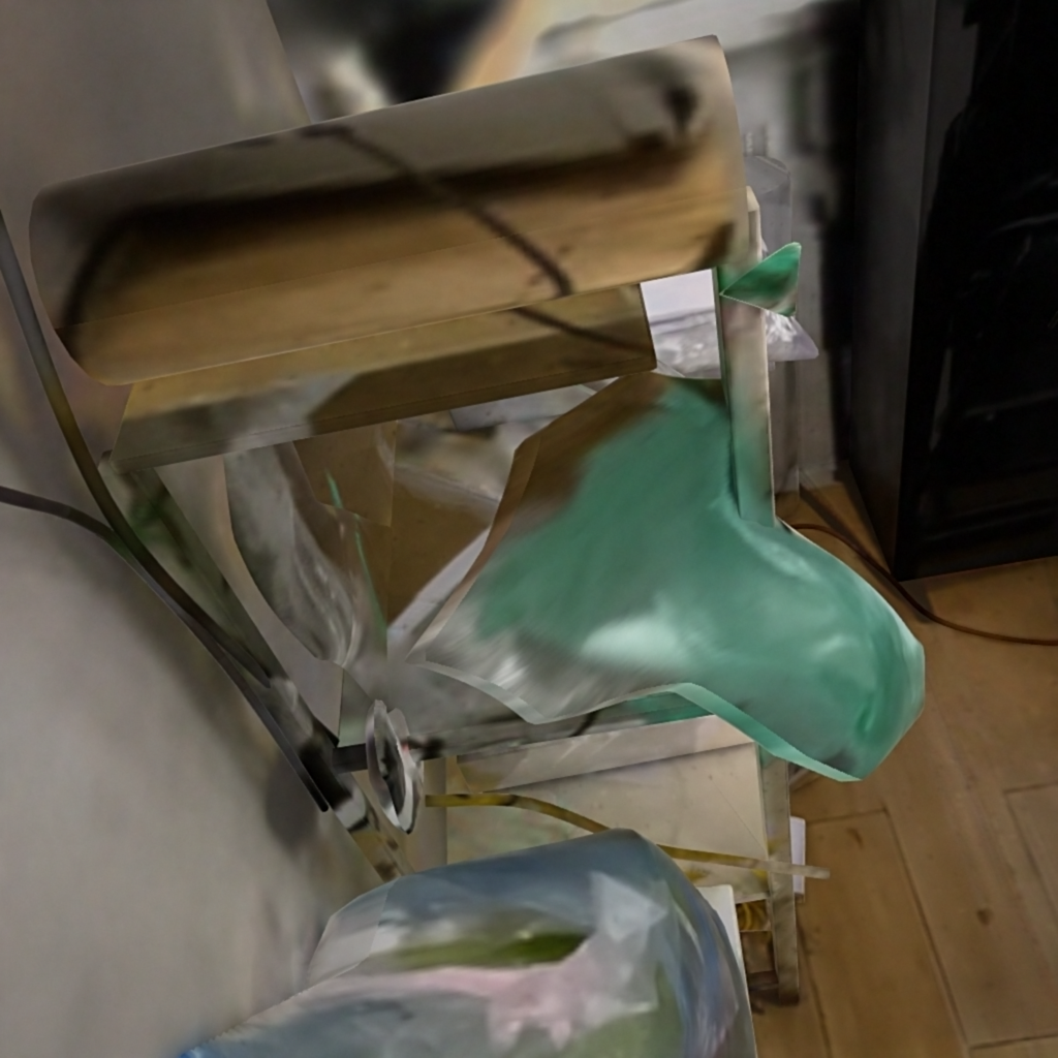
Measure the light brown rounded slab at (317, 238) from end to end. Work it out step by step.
True size ≈ 32.5 cm
Endpoints: (41, 300), (741, 145)
Size in pixels = √((741 − 41)² + (300 − 145)²) = 717 px
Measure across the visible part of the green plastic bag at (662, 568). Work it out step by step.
True size ≈ 30.0 cm
Endpoints: (504, 491), (924, 696)
Size in pixels = √((924 − 504)² + (696 − 491)²) = 467 px
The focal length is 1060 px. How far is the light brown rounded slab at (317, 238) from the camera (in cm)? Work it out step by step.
Distance from the camera = focal length × true size / size in pixels = 1060 × 32.5 / 717 = 48.0 cm
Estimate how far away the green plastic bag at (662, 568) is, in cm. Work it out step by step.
Distance from the camera = focal length × true size / size in pixels = 1060 × 30.0 / 467 = 68.1 cm
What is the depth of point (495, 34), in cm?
126.5
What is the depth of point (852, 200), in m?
1.453
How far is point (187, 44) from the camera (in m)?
0.941
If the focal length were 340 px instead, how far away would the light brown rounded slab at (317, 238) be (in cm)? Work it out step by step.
Distance from the camera = focal length × true size / size in pixels = 340 × 32.5 / 717 = 15.4 cm
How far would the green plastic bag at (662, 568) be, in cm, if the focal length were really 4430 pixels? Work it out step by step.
Distance from the camera = focal length × true size / size in pixels = 4430 × 30.0 / 467 = 284.6 cm
